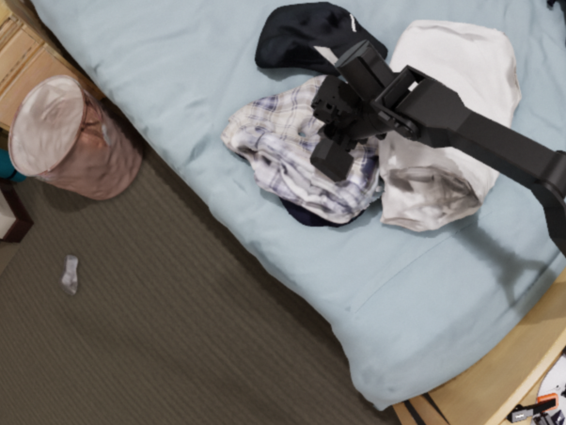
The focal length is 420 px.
Find the distance between the round hamper @ (x=88, y=163) and the camera. No need to be exact.
Answer:
The round hamper @ (x=88, y=163) lies at roughly 1.4 m from the camera.
Who's closer to the camera, the point at (x=15, y=402) or the point at (x=215, y=14)?
Answer:
Between the point at (x=15, y=402) and the point at (x=215, y=14), the one closer to the camera is the point at (x=215, y=14).
Could you estimate how much farther the point at (x=93, y=114) is from the camera than the point at (x=333, y=284)? No need to be exact.
Answer:
Taking the point at (x=333, y=284) as the reference, the point at (x=93, y=114) is farther away by 0.6 m.
Can you tell how far the point at (x=20, y=295) is from the camera? No need to be exact.
Answer:
In camera coordinates, the point at (x=20, y=295) has a depth of 1.7 m.
